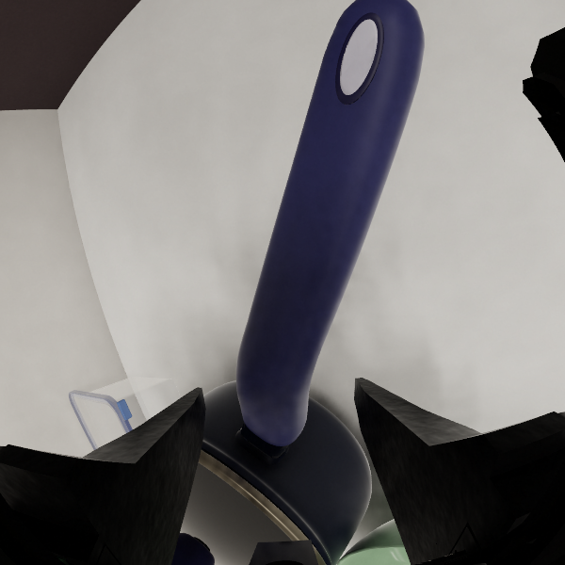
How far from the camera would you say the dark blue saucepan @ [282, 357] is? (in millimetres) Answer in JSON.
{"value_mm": 85}
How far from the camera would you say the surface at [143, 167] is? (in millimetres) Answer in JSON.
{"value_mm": 235}
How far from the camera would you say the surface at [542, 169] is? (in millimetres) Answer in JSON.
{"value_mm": 108}
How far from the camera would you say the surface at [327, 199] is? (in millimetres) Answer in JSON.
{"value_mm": 67}
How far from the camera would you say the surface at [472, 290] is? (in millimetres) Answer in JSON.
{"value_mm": 139}
